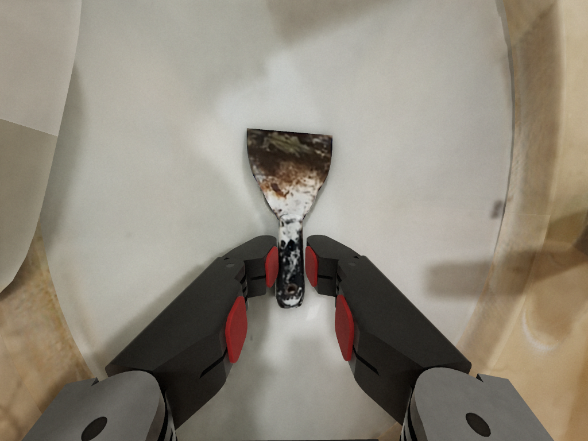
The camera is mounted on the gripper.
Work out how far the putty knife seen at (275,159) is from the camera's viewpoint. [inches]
8.5 in.

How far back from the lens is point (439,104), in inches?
6.9 in.

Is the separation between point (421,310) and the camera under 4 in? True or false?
False.

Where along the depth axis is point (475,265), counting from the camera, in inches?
6.2 in.

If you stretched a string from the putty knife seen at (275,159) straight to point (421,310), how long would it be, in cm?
20.7 cm.

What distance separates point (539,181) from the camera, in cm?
12.7 cm.

